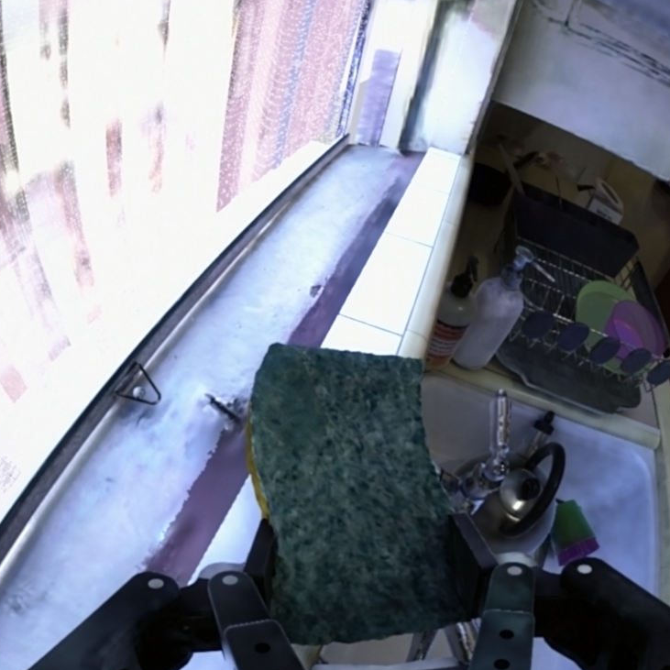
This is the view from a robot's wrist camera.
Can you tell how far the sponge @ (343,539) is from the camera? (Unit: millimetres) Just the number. 123
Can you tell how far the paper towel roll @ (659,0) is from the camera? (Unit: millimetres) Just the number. 228
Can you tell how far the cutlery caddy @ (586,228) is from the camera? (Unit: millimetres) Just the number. 712
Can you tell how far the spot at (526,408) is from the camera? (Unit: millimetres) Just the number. 602
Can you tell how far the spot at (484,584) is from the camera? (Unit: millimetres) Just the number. 98
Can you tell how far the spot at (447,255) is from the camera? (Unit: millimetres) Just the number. 325
